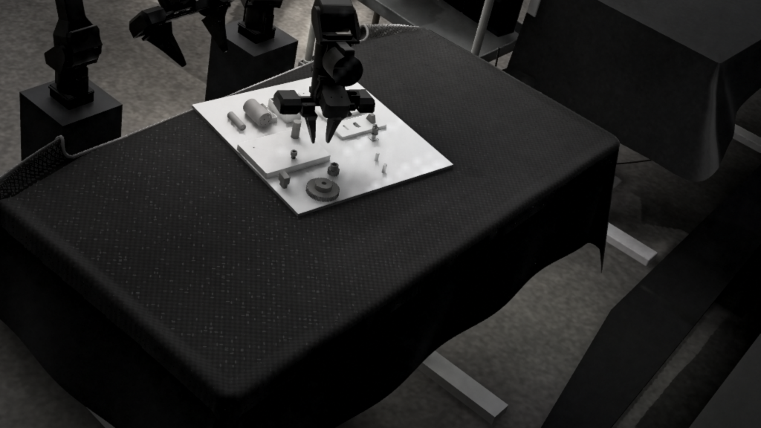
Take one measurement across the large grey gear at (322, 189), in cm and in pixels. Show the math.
Actual size ≈ 6.4 cm
Edge pixels: (306, 189), (339, 189)
Apparent size = 339 - 306 = 33 px
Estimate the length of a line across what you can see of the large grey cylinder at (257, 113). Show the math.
Actual size ≈ 6.5 cm
Edge pixels: (246, 101), (268, 124)
Apparent size = √((268 - 246)² + (124 - 101)²) = 32 px
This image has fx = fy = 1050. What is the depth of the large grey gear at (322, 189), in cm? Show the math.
Distance from the camera = focal length × actual size / apparent size = 1050 × 6.4 / 33 = 203.6 cm
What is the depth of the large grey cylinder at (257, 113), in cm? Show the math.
Distance from the camera = focal length × actual size / apparent size = 1050 × 6.5 / 32 = 213.3 cm
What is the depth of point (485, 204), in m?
2.048
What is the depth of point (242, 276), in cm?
175.8
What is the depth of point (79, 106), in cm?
205.5
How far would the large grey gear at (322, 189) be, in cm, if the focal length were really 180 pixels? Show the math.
Distance from the camera = focal length × actual size / apparent size = 180 × 6.4 / 33 = 34.9 cm
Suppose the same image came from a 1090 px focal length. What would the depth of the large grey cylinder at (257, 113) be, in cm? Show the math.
Distance from the camera = focal length × actual size / apparent size = 1090 × 6.5 / 32 = 221.4 cm
